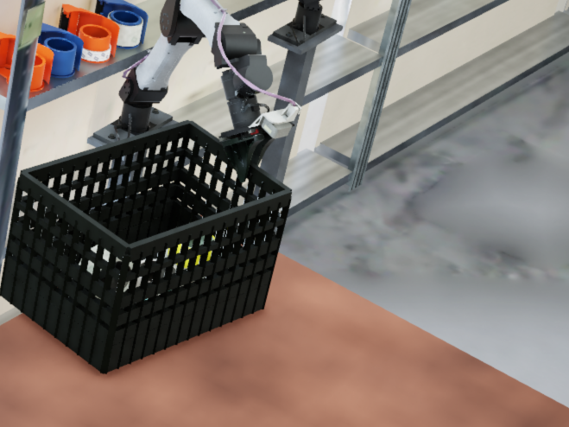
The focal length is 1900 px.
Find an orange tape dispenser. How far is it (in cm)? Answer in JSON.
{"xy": [94, 37], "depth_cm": 434.0}
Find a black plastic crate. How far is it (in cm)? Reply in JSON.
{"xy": [215, 298], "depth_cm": 357.9}
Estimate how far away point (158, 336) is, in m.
3.501
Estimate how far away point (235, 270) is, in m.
3.582
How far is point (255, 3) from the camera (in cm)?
484.4
